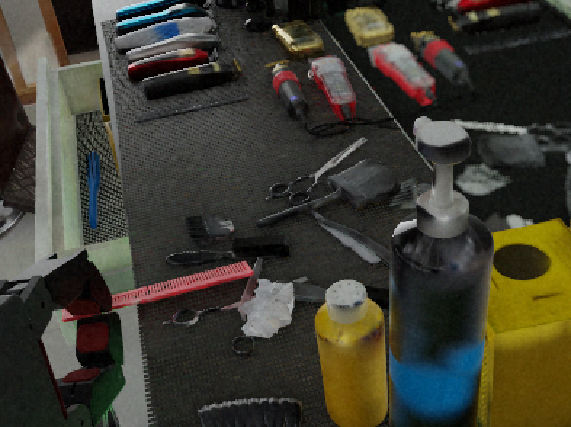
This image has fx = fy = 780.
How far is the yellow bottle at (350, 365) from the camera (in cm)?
66.0
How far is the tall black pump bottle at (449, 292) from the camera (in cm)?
54.6
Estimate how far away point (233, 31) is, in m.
1.417
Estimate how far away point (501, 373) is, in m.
0.613
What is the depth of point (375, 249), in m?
0.880
